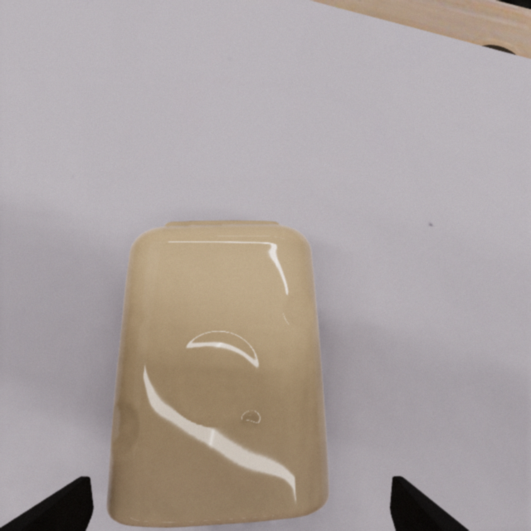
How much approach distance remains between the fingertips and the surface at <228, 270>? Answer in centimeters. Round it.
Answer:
3 centimeters or so.
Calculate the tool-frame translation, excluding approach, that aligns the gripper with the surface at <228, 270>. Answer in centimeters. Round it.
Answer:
Move 1 centimeter to the left and 7 centimeters up.
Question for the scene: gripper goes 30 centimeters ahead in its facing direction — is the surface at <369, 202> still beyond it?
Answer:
no
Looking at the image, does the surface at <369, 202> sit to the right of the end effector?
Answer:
yes
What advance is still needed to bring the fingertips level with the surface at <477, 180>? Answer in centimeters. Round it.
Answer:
About 15 centimeters.
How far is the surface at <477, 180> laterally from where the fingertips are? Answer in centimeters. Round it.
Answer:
Something like 17 centimeters to the right.
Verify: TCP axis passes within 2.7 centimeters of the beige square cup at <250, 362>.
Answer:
no
